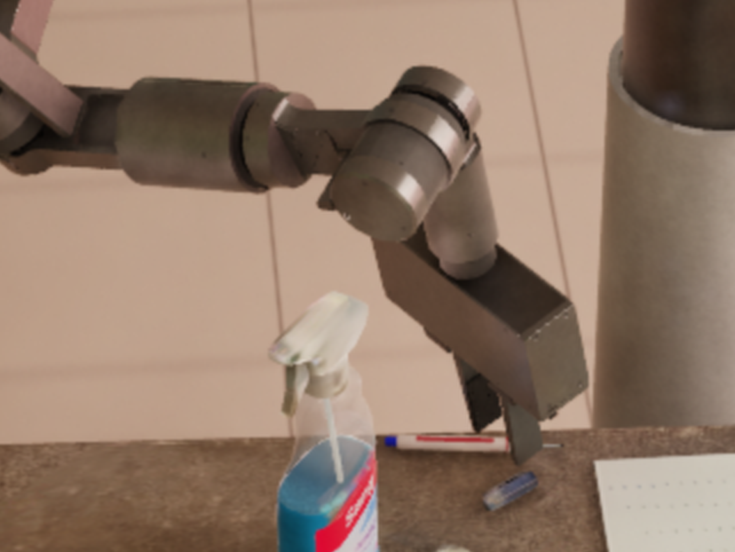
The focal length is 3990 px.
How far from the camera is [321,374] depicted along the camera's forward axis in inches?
99.82

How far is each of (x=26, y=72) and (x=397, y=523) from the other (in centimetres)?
43.0

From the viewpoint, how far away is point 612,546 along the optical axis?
8.989 feet

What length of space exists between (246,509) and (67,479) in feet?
0.424

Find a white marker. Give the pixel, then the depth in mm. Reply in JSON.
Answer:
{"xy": [443, 443], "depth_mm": 2813}

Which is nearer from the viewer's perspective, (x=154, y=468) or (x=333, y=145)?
(x=333, y=145)

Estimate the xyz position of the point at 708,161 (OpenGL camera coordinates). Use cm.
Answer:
(24.8, 8.3, -289.4)

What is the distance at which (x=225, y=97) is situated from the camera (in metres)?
2.539

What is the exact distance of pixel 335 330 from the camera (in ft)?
8.299

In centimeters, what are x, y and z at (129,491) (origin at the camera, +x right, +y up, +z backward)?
(-16.6, -15.0, -279.0)

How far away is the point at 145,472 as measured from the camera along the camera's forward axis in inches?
110.38

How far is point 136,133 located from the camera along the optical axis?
8.421ft

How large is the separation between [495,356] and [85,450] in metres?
0.359

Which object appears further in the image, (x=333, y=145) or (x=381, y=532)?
(x=381, y=532)

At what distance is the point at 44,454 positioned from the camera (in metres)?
2.818

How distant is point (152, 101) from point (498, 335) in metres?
0.270

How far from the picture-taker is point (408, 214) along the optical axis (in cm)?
244.6
